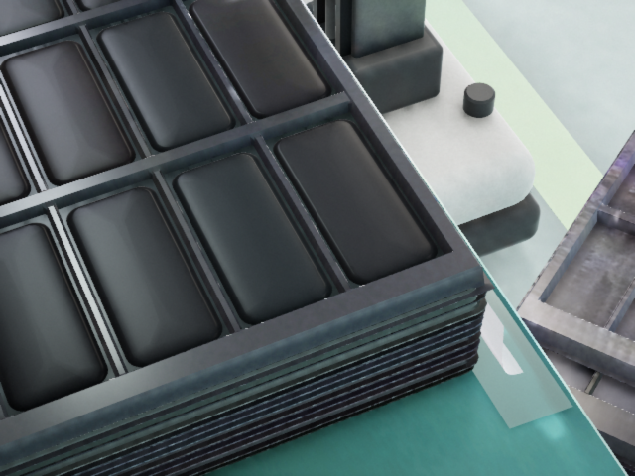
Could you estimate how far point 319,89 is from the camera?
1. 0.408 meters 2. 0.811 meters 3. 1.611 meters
2
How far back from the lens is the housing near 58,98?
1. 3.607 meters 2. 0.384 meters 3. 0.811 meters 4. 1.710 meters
3
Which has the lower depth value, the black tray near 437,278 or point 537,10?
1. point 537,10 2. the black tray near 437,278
2
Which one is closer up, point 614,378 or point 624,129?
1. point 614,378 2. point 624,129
1
